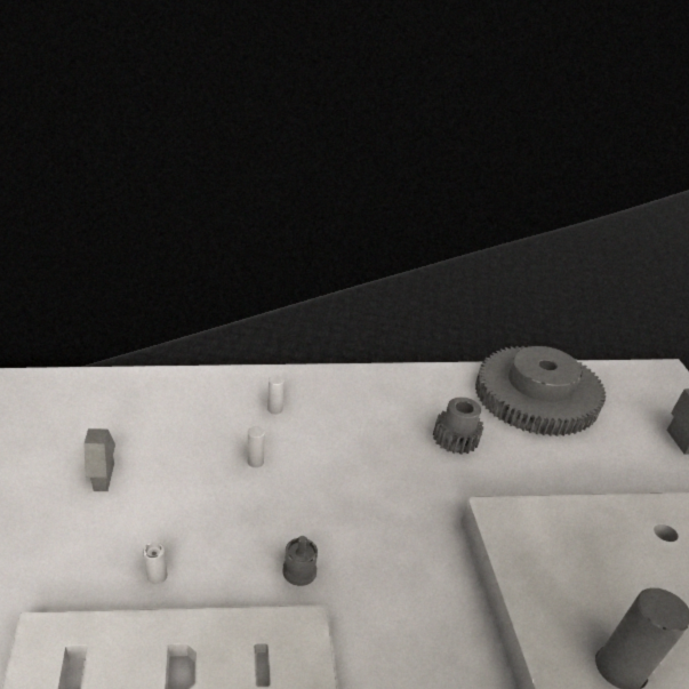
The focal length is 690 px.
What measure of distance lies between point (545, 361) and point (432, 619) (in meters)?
0.162

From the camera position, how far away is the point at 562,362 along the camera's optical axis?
371 mm

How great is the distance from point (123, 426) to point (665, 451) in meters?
0.263

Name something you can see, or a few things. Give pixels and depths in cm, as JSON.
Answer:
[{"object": "grey peg", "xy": [633, 662], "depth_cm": 22.3}, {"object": "grey block", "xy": [103, 449], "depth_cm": 28.3}]

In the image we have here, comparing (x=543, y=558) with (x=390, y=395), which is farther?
(x=390, y=395)

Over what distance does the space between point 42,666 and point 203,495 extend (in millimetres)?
102

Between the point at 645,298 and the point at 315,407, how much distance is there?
0.823 ft

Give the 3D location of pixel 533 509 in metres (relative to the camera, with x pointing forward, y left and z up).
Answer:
(0.294, -0.077, -0.070)

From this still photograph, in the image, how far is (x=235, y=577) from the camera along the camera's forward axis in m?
0.264

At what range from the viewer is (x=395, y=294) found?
18.32 inches

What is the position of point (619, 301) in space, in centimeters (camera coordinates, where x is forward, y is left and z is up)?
(48.0, -17.4, 2.4)

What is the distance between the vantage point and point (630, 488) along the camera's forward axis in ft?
1.081

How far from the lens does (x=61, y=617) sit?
0.230m

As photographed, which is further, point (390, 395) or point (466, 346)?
point (466, 346)

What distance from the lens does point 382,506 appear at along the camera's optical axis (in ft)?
0.996

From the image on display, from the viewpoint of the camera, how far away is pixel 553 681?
0.752ft

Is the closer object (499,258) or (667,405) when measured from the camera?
(667,405)

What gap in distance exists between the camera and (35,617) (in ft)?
0.752
